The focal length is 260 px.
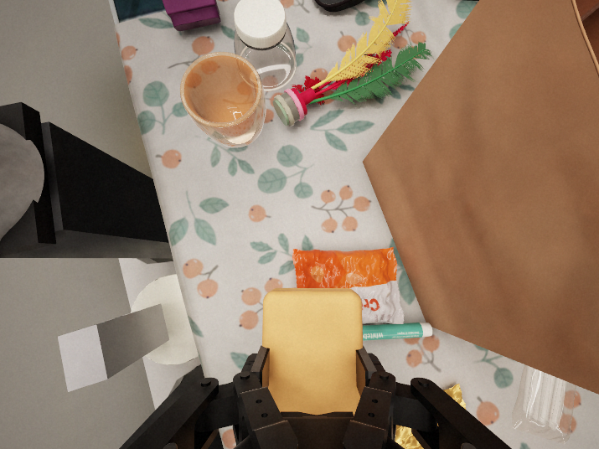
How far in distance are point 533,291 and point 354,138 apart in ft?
0.789

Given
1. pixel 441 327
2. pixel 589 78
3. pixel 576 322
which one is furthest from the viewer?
pixel 441 327

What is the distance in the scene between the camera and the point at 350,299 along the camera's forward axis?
173mm

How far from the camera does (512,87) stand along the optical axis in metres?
0.135

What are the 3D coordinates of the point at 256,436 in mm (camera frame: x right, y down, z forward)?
(-14, 70, 86)

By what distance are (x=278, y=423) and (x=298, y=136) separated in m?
0.299

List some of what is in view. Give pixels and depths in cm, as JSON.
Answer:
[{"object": "colourful feather toy", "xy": [291, 98], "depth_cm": 29.7}, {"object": "amber clear cup", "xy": [214, 100], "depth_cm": 30.1}, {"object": "green marker", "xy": [426, 330], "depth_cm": 28.4}, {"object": "purple toy brick", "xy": [193, 8], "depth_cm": 31.8}]

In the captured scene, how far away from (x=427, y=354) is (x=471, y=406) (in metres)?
0.073

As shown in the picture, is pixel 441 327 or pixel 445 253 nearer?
pixel 445 253

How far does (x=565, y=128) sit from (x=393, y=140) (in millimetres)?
143

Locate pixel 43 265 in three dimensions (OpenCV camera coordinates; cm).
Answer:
(-98.0, 15.5, 101.6)

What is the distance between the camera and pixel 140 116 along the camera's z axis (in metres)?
0.332

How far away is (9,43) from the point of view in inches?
44.74

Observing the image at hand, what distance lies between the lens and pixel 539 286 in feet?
0.494

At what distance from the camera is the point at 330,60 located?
1.127 ft

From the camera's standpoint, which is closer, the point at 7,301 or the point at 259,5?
the point at 259,5

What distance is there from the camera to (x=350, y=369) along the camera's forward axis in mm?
167

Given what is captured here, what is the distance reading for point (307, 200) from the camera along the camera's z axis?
319 mm
